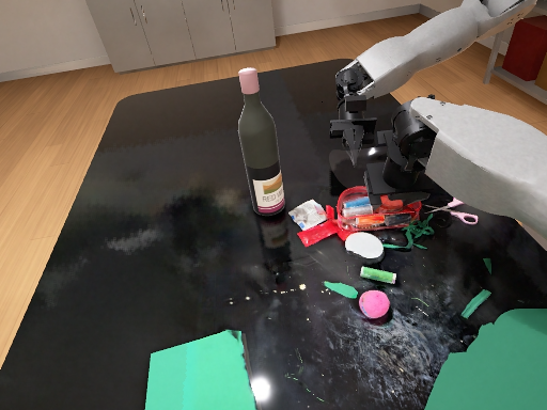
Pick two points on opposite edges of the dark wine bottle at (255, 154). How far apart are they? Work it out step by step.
Physical size ~ 6.6 cm
Endpoints: (243, 157), (278, 151)
Size in the image = sqrt((278 - 243)**2 + (157 - 151)**2) = 36 px
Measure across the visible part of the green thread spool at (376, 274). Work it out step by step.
Physical size ~ 5.5 cm
Endpoints: (361, 271), (395, 278)
Size in the image = sqrt((395 - 361)**2 + (278 - 271)**2) = 35 px
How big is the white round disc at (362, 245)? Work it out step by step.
Physical size ~ 6.6 cm
Endpoints: (345, 245), (382, 245)
Size in the image = 382 - 345 = 37 px
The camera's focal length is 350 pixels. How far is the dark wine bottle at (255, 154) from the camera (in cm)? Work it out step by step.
Distance from the camera = focal length * physical size / size in the image = 350 * 6.6 / 36 = 64.2 cm
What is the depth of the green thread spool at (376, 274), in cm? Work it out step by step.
Distance from the camera = focal length * physical size / size in the image = 350 * 5.5 / 35 = 55.0 cm
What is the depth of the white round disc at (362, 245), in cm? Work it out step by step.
Distance from the camera = focal length * physical size / size in the image = 350 * 6.6 / 37 = 62.4 cm
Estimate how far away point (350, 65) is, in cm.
86.7
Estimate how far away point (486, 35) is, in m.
0.877
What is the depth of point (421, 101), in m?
0.479
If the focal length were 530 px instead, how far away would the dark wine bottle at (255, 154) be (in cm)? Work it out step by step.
Distance from the camera = focal length * physical size / size in the image = 530 * 6.6 / 36 = 97.2 cm
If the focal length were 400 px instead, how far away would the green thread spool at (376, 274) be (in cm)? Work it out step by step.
Distance from the camera = focal length * physical size / size in the image = 400 * 5.5 / 35 = 62.9 cm
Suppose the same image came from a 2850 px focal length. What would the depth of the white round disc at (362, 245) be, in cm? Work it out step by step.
Distance from the camera = focal length * physical size / size in the image = 2850 * 6.6 / 37 = 508.4 cm
